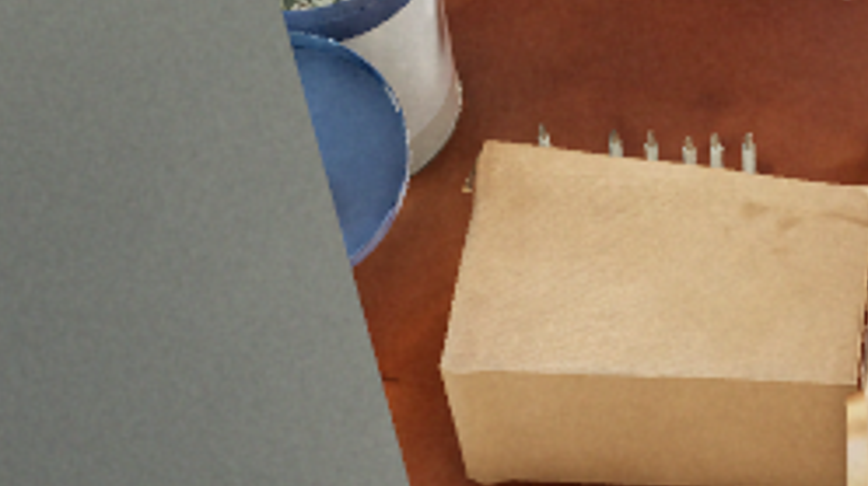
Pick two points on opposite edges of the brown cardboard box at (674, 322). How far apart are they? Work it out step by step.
Actual size ≈ 16.6 cm
Edges: (654, 485), (694, 164)
Apparent size = √((694 - 654)² + (485 - 164)²) = 323 px
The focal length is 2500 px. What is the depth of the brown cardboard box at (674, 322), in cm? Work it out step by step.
Depth = focal length · actual size / apparent size = 2500 · 16.6 / 323 = 128.5 cm
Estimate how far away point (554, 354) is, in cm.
122.1
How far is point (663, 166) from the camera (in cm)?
128.5
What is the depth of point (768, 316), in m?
1.221
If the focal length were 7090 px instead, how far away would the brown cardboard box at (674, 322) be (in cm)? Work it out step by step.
Depth = focal length · actual size / apparent size = 7090 · 16.6 / 323 = 364.4 cm
